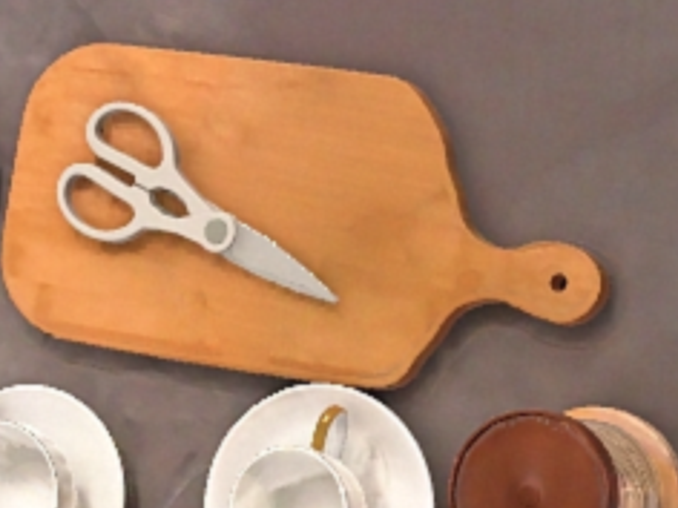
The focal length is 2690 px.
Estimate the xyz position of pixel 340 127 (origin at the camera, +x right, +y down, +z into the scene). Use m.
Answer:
(0.001, -0.074, 1.582)

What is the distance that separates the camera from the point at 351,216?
1574 mm

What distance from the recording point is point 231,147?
1.610 meters

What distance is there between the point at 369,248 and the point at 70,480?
0.229 metres

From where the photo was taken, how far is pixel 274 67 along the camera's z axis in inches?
63.11

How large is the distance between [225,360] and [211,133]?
0.137m

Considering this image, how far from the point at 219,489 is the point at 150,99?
24.2 centimetres

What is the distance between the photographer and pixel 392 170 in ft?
5.138

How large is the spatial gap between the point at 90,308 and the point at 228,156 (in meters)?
0.128

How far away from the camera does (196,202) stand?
5.262 ft

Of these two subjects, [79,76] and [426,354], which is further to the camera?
[79,76]

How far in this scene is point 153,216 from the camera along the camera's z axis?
161.5cm

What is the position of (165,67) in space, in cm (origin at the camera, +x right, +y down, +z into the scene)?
(-10.6, -11.4, 163.3)

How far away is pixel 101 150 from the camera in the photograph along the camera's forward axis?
1633mm

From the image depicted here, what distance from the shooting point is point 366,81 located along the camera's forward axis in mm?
1578

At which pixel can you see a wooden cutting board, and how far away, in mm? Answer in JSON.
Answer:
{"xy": [377, 167], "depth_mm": 1570}
